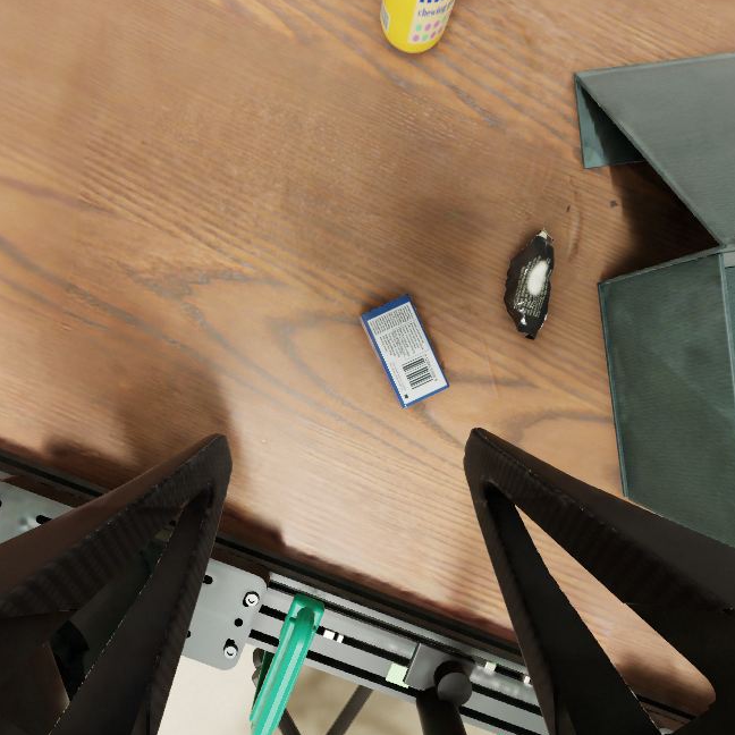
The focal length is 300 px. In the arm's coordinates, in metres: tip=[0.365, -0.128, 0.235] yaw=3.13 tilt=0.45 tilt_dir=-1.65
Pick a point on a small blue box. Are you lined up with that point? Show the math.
Small blue box: pixel (405, 345)
Where the gripper would land: (339, 387)
Gap right in the image ≈ 0.049 m
Gap up in the image ≈ 0.033 m
Image right, in the arm's axes = (cos(yaw), sin(yaw)) = (cos(3.13), sin(3.13)) = (-1.000, 0.012)
Image up, in the arm's axes = (-sin(yaw), cos(yaw)) = (-0.012, -1.000)
Move = gap right × image right + gap up × image up = 0.049 × (-1.000, 0.012) + 0.033 × (-0.012, -1.000) = (-0.049, -0.032) m
New position = tip + move = (0.365, -0.128) + (-0.049, -0.032) = (0.316, -0.160) m
Length of the move = √((-0.049)² + (-0.032)²) = 0.059 m
Lined up (within 0.02 m)? 0.059 ≥ 0.02, so no
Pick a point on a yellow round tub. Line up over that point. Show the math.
Yellow round tub: pixel (404, 20)
Where the gripper would land: (339, 387)
Gap right in the image ≈ 0.051 m
Gap up in the image ≈ 0.265 m
Image right, in the arm's axes = (cos(yaw), sin(yaw)) = (cos(3.13), sin(3.13)) = (-1.000, 0.012)
Image up, in the arm's axes = (-sin(yaw), cos(yaw)) = (-0.012, -1.000)
Move = gap right × image right + gap up × image up = 0.051 × (-1.000, 0.012) + 0.265 × (-0.012, -1.000) = (-0.054, -0.264) m
New position = tip + move = (0.365, -0.128) + (-0.054, -0.264) = (0.311, -0.392) m
Length of the move = √((-0.054)² + (-0.264)²) = 0.269 m
Lined up already (within 0.02 m)? 0.269 ≥ 0.02, so no
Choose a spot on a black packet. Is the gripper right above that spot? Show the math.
Black packet: pixel (524, 295)
Where the gripper would land: (339, 387)
Gap right in the image ≈ 0.142 m
Gap up in the image ≈ 0.070 m
Image right, in the arm's axes = (cos(yaw), sin(yaw)) = (cos(3.13), sin(3.13)) = (-1.000, 0.012)
Image up, in the arm's axes = (-sin(yaw), cos(yaw)) = (-0.012, -1.000)
Move = gap right × image right + gap up × image up = 0.142 × (-1.000, 0.012) + 0.070 × (-0.012, -1.000) = (-0.143, -0.068) m
New position = tip + move = (0.365, -0.128) + (-0.143, -0.068) = (0.222, -0.196) m
Length of the move = √((-0.143)² + (-0.068)²) = 0.158 m
Lined up (within 0.02 m)? 0.158 ≥ 0.02, so no
